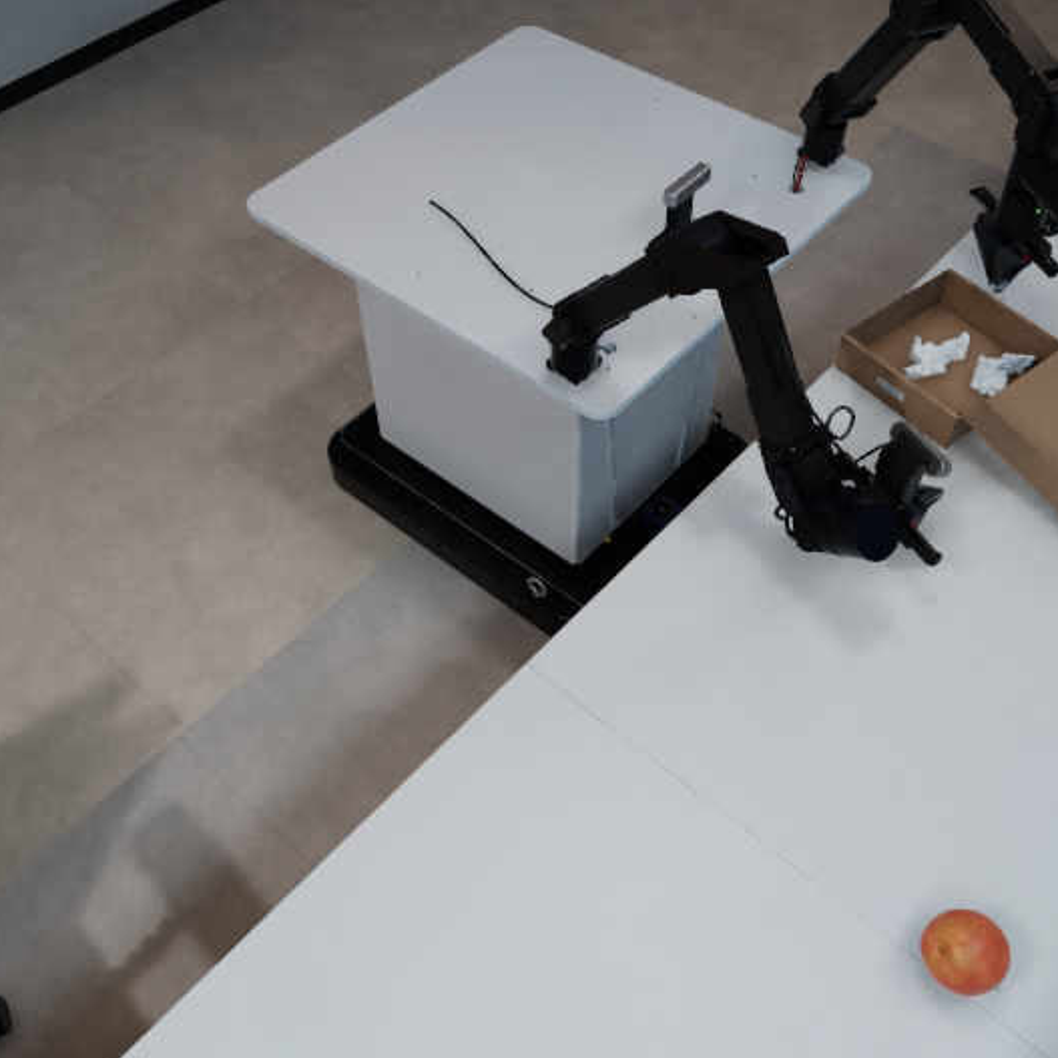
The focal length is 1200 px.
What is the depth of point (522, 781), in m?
1.22
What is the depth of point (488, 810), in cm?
119.8
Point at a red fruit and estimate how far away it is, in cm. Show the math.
Pixel: (950, 954)
Edge pixels: (935, 981), (995, 921)
Size in pixels = sqrt((995 - 935)^2 + (981 - 921)^2) = 85 px
Actual size: about 7.4 cm
Distance = focal length * actual size / size in pixels = 1200 * 7.4 / 85 = 104.5 cm
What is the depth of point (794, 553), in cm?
138.8
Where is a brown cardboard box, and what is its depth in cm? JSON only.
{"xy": [1052, 418], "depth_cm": 144.6}
